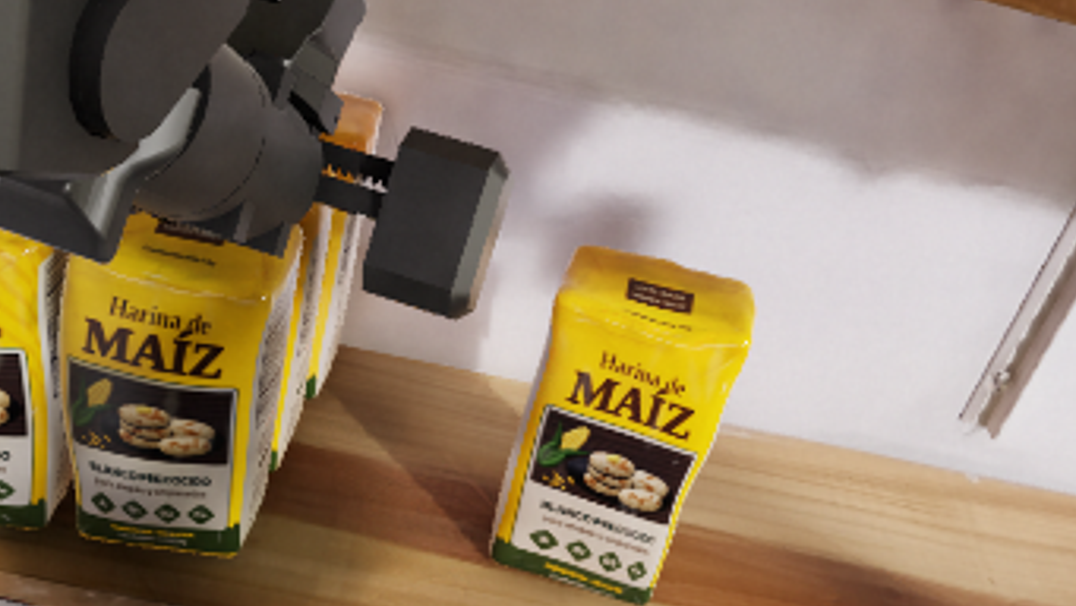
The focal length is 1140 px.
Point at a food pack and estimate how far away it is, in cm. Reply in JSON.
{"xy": [623, 452], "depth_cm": 61.9}
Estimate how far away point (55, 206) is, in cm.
29.3
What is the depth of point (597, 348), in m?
0.591
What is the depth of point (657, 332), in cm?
57.9
